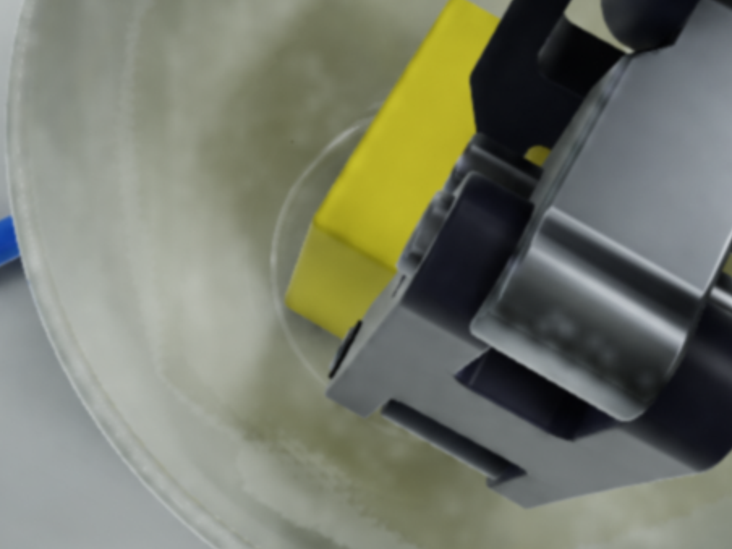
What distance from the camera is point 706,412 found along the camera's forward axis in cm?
9.4

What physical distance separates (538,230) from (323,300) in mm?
149

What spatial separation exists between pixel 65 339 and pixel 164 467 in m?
0.021

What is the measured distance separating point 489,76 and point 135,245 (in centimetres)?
10.8

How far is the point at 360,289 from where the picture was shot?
22.5cm

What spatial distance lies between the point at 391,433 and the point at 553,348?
0.163m

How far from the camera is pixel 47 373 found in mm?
254

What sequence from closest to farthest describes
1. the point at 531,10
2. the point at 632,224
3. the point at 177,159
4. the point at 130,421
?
the point at 632,224, the point at 531,10, the point at 130,421, the point at 177,159

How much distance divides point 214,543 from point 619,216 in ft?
0.294

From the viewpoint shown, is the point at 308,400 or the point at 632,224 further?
the point at 308,400

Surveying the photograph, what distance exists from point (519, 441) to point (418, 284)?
0.093 feet

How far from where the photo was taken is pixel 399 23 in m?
0.265

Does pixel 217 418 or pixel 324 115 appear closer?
pixel 217 418

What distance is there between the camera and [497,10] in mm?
265

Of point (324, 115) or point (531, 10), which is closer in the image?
point (531, 10)

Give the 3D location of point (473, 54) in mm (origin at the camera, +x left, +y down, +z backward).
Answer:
(-18, -37, -222)

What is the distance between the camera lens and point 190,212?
0.246 m

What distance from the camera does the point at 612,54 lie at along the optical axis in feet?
0.454

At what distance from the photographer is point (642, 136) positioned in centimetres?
9.6

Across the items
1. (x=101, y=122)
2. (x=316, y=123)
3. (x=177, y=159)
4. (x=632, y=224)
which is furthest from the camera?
(x=316, y=123)

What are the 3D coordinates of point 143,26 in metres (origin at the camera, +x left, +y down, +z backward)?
(0.038, -0.042, -0.223)

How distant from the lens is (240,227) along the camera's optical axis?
257mm

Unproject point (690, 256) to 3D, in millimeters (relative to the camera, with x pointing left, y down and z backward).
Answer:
(-23, -1, -94)
